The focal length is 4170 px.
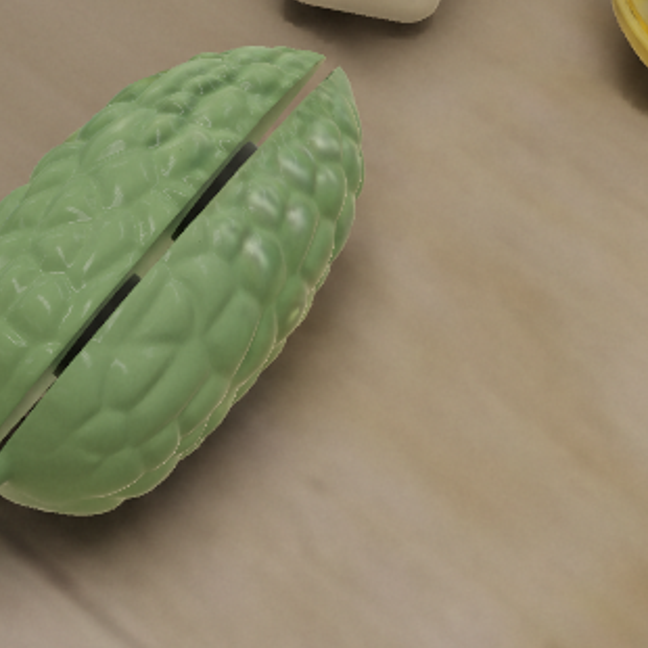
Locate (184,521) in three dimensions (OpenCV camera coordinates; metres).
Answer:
(-0.020, 0.028, 0.591)

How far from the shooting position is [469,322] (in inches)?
24.41

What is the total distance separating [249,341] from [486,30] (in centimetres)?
10.4

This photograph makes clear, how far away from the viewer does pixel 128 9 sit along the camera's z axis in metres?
0.67

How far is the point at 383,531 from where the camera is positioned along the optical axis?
0.59 metres

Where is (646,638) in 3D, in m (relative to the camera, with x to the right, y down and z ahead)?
(0.045, 0.044, 0.579)

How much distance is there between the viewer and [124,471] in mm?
569

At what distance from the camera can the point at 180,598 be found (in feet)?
1.91

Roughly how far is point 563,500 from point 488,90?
0.09 meters

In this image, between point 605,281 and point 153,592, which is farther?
point 605,281

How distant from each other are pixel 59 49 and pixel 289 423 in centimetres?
8.8

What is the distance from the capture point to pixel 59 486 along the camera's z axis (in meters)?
0.57

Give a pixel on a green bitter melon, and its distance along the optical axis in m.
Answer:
(67, 454), 0.565 m

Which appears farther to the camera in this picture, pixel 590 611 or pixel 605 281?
pixel 605 281

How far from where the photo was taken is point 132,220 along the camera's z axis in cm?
57.3

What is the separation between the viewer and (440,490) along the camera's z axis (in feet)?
1.96
